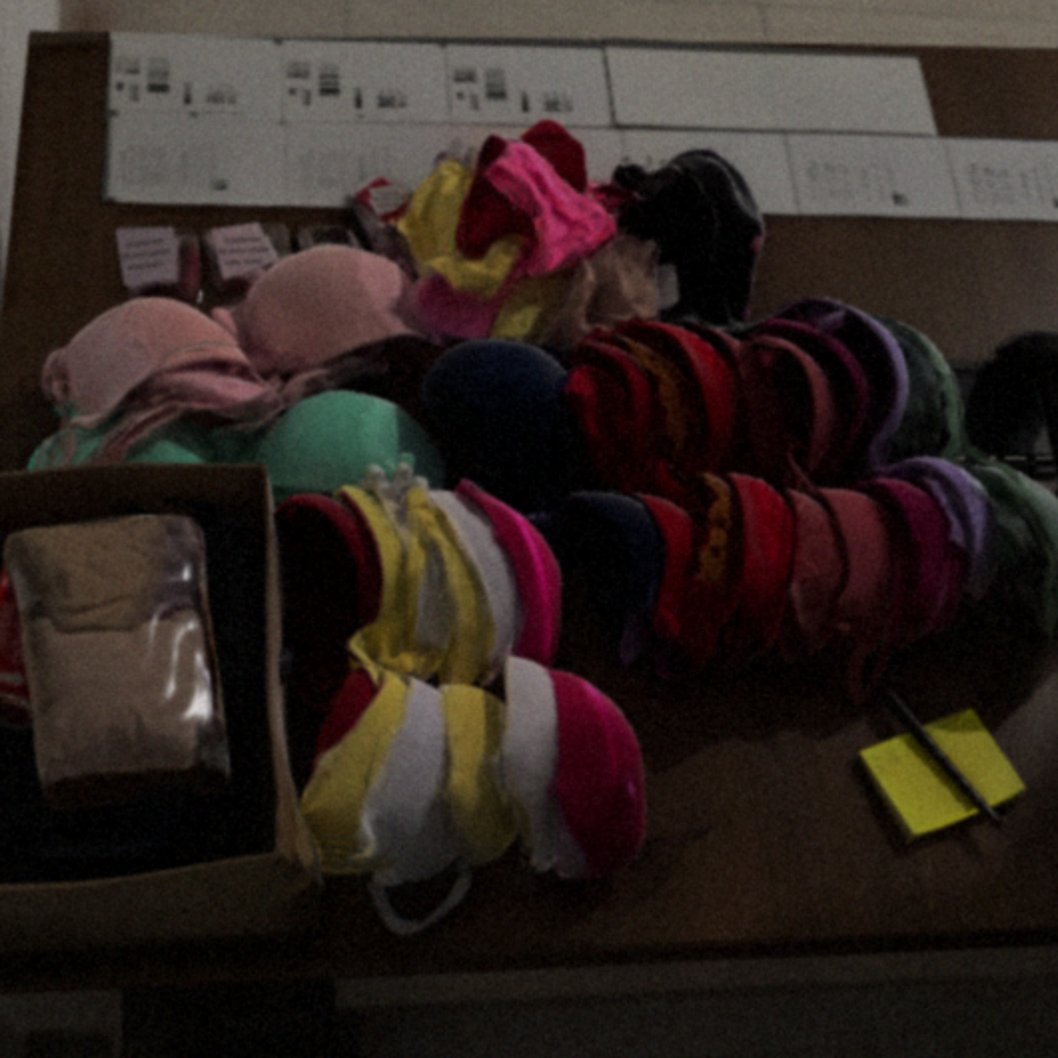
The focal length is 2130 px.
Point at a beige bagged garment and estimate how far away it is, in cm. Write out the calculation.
Position in the image: (104, 587)
Edge pixels: (99, 519), (133, 802)
Apparent size = sqrt((133 - 99)^2 + (802 - 519)^2) = 285 px
Real size ≈ 19.8 cm
Depth = focal length * real size / apparent size = 2130 * 19.8 / 285 = 148.0 cm
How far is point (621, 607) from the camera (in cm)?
161.0
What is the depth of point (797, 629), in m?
1.549
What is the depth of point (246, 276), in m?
1.756
